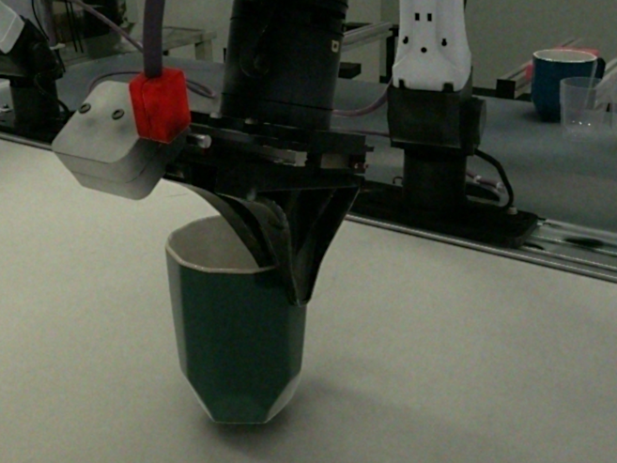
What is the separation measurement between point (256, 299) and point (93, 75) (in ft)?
3.560

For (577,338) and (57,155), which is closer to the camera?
(57,155)

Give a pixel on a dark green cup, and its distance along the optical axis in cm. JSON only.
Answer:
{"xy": [241, 363], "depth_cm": 43.1}

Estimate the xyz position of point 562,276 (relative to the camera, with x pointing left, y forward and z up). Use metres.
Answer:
(-0.220, 0.658, -0.039)

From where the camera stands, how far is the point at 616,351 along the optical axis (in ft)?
1.808

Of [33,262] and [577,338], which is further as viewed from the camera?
[33,262]

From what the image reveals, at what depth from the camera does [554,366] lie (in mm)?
535

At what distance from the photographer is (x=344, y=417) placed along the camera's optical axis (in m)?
0.487

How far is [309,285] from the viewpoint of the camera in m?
0.434

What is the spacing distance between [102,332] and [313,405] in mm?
186

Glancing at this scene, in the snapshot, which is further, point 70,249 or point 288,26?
point 70,249

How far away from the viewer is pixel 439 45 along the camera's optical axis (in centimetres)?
64.5

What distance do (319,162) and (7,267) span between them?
0.428 metres

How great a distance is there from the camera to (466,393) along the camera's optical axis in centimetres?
50.8

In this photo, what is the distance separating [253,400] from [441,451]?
117mm

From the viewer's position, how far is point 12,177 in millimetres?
909

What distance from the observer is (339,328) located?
1.919ft

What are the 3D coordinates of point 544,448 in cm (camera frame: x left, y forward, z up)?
(-14.1, 45.8, -13.0)
